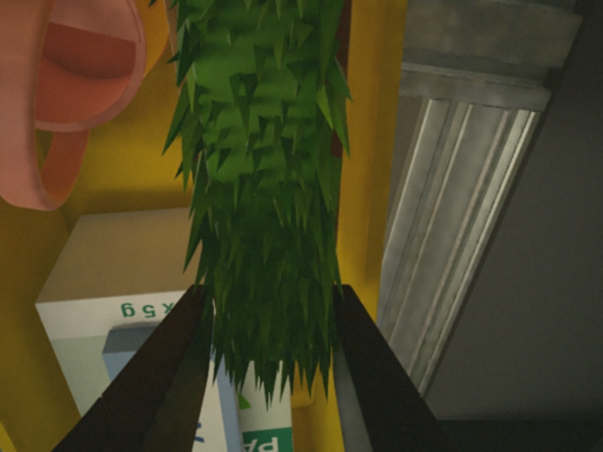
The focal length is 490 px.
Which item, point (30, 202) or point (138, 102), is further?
point (138, 102)

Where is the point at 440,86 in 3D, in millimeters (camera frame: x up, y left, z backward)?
(59, -58, -208)

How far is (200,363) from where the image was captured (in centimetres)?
10.3

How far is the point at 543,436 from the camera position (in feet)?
5.692

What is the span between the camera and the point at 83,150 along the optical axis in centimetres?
17.2

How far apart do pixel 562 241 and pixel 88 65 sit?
236 millimetres

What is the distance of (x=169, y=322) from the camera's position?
3.93 inches

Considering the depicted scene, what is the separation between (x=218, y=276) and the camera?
0.102 metres

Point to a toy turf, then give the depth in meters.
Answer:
(273, 301), 0.106 meters

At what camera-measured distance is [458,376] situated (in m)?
0.305

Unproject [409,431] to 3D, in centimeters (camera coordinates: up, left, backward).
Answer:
(-3.2, -1.7, -7.7)

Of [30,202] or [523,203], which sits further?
[523,203]

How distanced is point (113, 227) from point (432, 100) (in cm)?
14.5

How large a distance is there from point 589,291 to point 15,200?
0.928ft

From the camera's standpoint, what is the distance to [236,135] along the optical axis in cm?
8.0

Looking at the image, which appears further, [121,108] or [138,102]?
[138,102]

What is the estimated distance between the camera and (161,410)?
0.083m

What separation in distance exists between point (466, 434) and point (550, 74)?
5.614 ft
